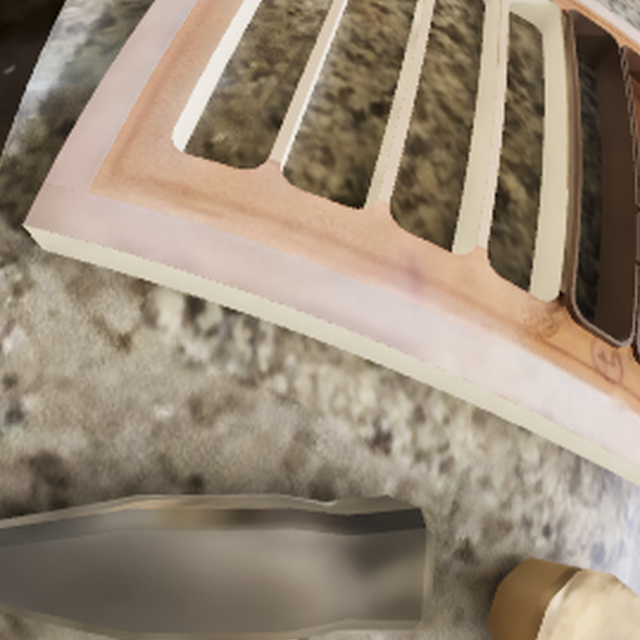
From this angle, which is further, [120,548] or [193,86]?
[193,86]

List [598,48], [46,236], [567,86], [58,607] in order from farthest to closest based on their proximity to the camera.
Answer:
[598,48] > [567,86] > [46,236] > [58,607]

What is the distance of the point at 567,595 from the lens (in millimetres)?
88

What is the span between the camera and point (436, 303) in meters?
0.103

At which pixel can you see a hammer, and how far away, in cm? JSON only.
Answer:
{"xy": [303, 550], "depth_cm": 7.7}

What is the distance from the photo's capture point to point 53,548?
0.068m

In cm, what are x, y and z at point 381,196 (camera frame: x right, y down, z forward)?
(1.4, -2.7, 10.7)

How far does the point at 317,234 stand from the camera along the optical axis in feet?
0.332

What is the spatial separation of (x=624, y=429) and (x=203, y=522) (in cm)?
10.2

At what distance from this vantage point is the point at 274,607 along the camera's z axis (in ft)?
0.242

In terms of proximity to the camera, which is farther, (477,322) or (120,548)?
(477,322)

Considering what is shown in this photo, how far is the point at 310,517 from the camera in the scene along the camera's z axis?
0.264 feet

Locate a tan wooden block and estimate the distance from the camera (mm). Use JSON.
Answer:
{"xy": [603, 631], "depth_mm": 87}

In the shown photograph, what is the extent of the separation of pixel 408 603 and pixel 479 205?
88mm

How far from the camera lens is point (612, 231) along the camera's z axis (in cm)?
13.4

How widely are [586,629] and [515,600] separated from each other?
0.063 ft

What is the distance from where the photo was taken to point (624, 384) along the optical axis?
112mm

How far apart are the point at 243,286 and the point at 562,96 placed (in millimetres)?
122

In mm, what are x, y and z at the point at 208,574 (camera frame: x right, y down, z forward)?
(-17, 42, 73)
